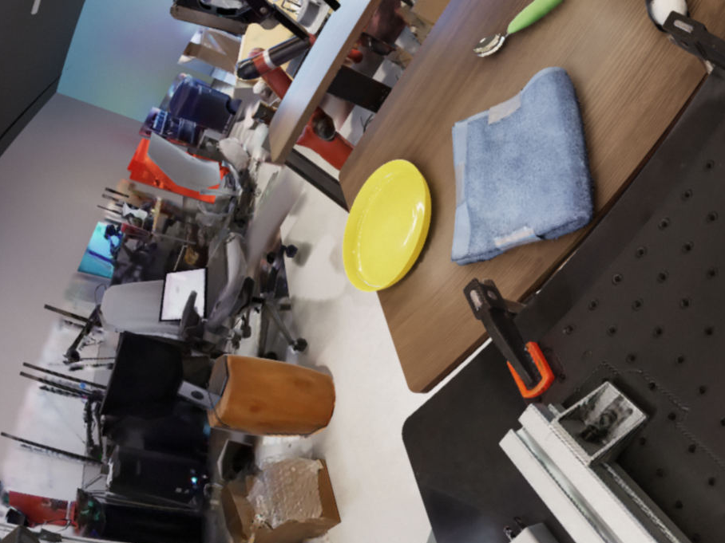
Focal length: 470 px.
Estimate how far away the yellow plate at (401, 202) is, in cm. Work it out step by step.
Actual span ~ 18.3 cm
Edges: (365, 291), (409, 161)
Apparent span = sqrt((409 - 365)**2 + (291 - 161)**2) = 137 px
Depth = focal length * actual span / apparent span = 470 * 18.3 / 137 = 62.8 cm
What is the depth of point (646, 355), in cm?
24.4
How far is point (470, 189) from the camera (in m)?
0.473
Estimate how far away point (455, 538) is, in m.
0.325
